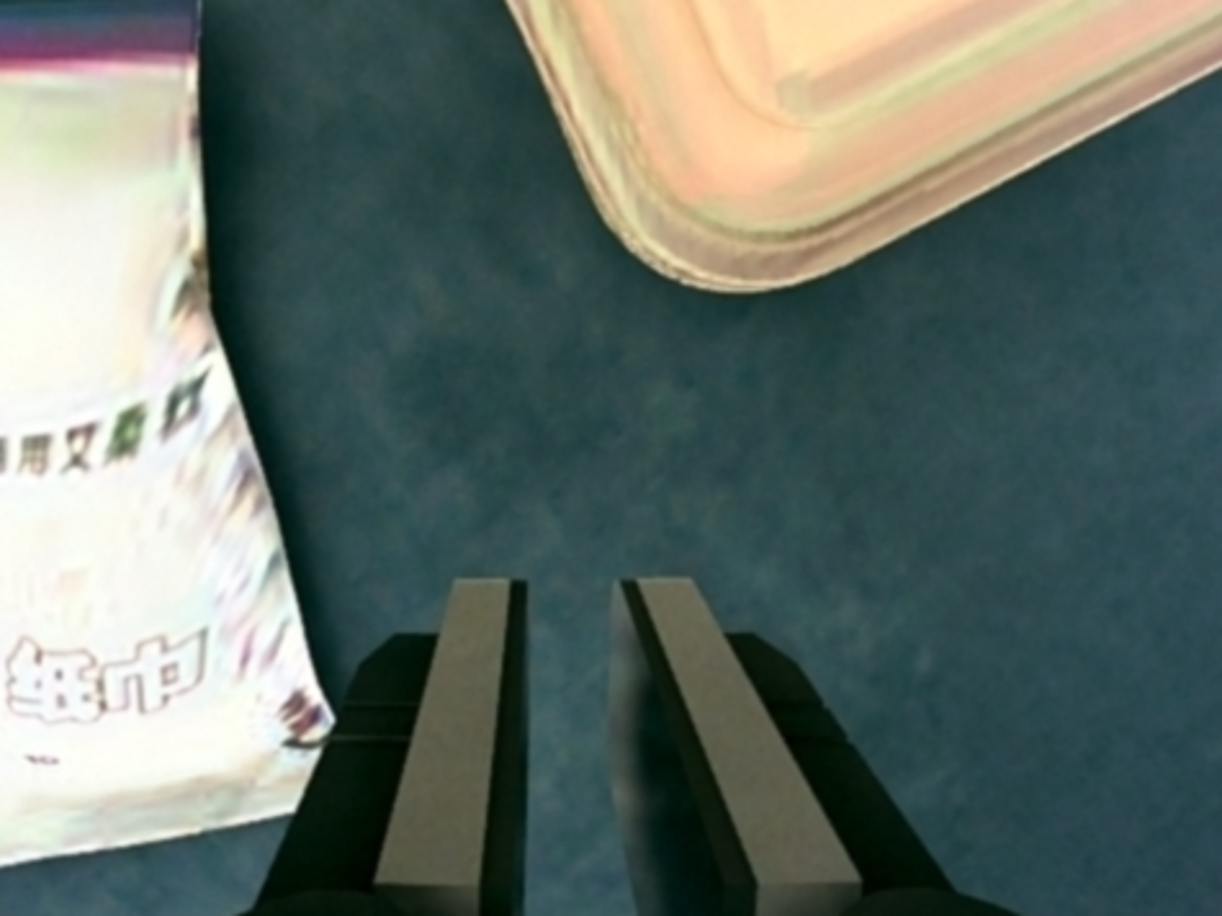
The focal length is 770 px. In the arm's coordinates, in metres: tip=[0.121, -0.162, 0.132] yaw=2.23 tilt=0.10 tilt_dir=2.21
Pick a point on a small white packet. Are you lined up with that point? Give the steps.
Small white packet: pixel (60, 340)
Going straight down, the gripper lands at: (483, 382)
Error right in the image ≈ -0.098 m
Error up in the image ≈ 0.018 m
Image right, in the arm's axes = (cos(yaw), sin(yaw)) = (cos(2.23), sin(2.23)) = (-0.612, 0.790)
Image up, in the arm's axes = (-sin(yaw), cos(yaw)) = (-0.790, -0.612)
Move = error right × image right + error up × image up = -0.098 × (-0.612, 0.790) + 0.018 × (-0.790, -0.612) = (0.046, -0.088) m
New position = tip + move = (0.121, -0.162) + (0.046, -0.088) = (0.167, -0.250) m
Distance to move = √(0.046² + (-0.088)²) = 0.099 m
Lined up (within 0.02 m)? 0.099 ≥ 0.02, so no
